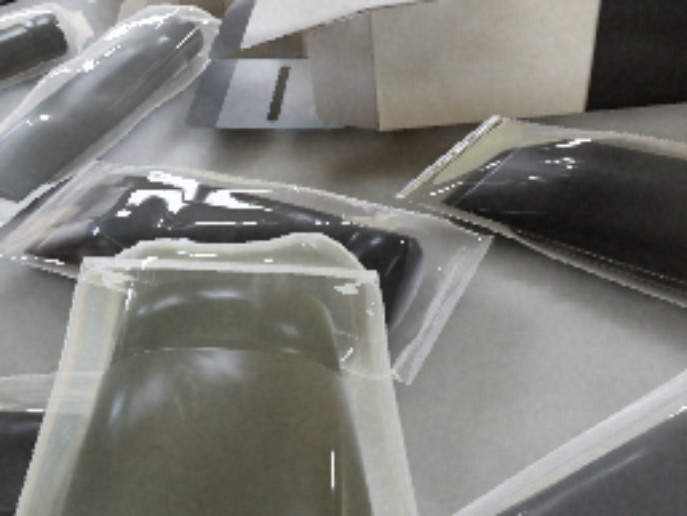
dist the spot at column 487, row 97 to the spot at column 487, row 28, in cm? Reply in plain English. Best guess: 2.7 centimeters.
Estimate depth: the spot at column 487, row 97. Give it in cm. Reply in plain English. 28.4 centimeters.
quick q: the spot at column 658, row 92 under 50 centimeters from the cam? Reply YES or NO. YES
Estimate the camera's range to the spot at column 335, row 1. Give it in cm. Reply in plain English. Maybe 27.6 centimeters.
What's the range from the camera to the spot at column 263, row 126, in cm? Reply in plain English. It's about 29.6 centimeters away.
